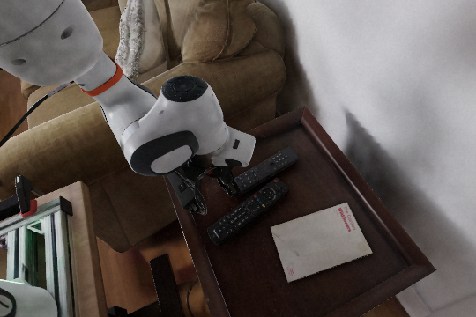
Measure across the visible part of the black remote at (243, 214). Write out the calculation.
Real size ≈ 20.9 cm
Edges: (211, 239), (284, 184)
Apparent size = √((284 − 211)² + (239 − 184)²) = 91 px
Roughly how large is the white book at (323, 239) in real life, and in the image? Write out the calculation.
Real size ≈ 18.5 cm
Edges: (279, 255), (359, 228)
Apparent size = √((359 − 279)² + (255 − 228)²) = 84 px
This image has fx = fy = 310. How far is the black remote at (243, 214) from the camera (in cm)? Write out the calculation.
Depth = focal length × real size ÷ apparent size = 310 × 20.9 ÷ 91 = 71.2 cm
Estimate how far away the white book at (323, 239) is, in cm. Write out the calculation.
Depth = focal length × real size ÷ apparent size = 310 × 18.5 ÷ 84 = 68.3 cm
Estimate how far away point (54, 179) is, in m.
0.871
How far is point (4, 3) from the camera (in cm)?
26.2
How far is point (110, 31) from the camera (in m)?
1.528
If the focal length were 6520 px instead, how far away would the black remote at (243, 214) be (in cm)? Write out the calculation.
Depth = focal length × real size ÷ apparent size = 6520 × 20.9 ÷ 91 = 1497.5 cm
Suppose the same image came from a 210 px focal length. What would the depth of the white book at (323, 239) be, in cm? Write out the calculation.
Depth = focal length × real size ÷ apparent size = 210 × 18.5 ÷ 84 = 46.2 cm
